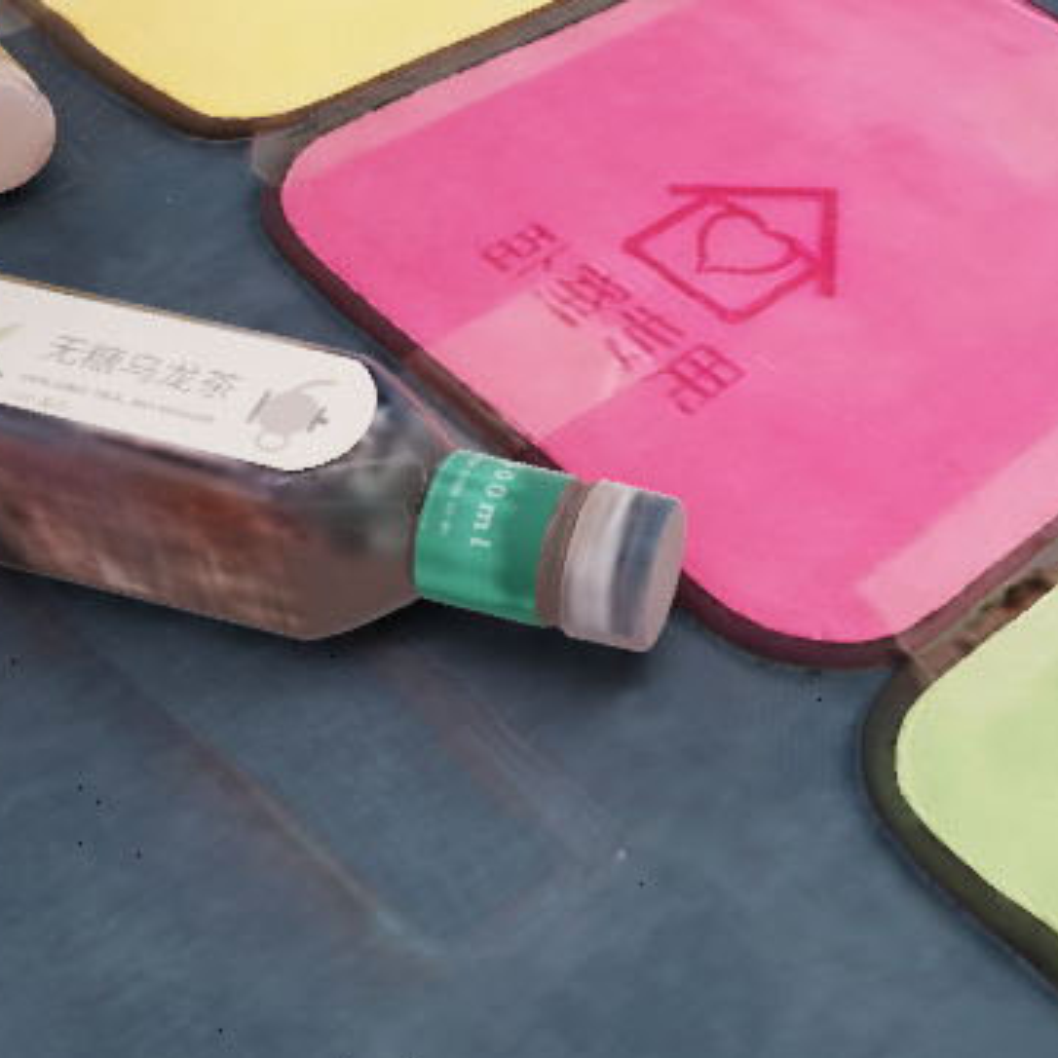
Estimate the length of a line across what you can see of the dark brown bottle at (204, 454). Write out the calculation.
Real span ≈ 7.2 cm
Opposite edges: (170, 607), (233, 327)
Apparent span = sqrt((233 - 170)^2 + (607 - 327)^2) = 287 px
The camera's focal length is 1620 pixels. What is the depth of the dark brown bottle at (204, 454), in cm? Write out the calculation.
Depth = focal length * real span / apparent span = 1620 * 7.2 / 287 = 40.6 cm
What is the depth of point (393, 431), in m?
0.387
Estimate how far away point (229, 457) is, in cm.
37.3
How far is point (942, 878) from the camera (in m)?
0.373
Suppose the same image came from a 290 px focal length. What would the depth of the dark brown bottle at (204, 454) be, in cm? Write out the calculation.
Depth = focal length * real span / apparent span = 290 * 7.2 / 287 = 7.3 cm
